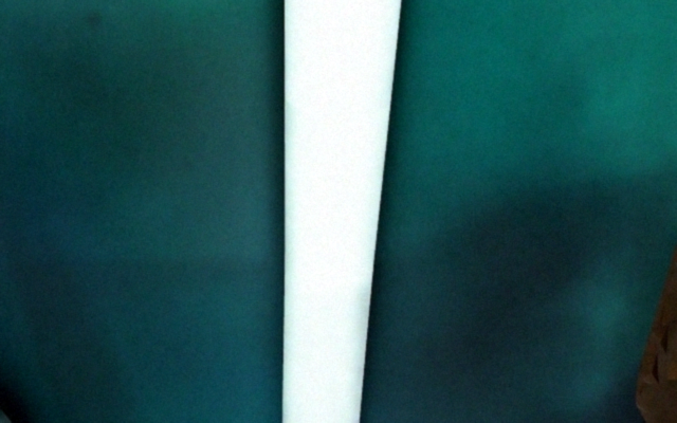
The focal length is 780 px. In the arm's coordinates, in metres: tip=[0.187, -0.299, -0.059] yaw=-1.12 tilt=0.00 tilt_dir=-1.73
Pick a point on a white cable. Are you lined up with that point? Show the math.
White cable: pixel (334, 242)
Where the gripper would land: (310, 275)
Error right in the picture ≈ 0.003 m
Error up in the picture ≈ 0.005 m
Picture right, in the arm's axes = (cos(yaw), sin(yaw)) = (cos(-1.12), sin(-1.12)) = (0.436, -0.900)
Picture up, in the arm's axes = (-sin(yaw), cos(yaw)) = (0.900, 0.436)
Move = error right * picture right + error up * picture up = 0.003 * (0.436, -0.900) + 0.005 * (0.900, 0.436) = (0.006, -0.001) m
Goal = tip + move = (0.187, -0.299) + (0.006, -0.001) = (0.193, -0.300) m
Distance to move = sqrt(0.006^2 + (-0.001)^2) = 0.006 m
Lined up (within 0.02 m)? 0.006 < 0.02, so yes
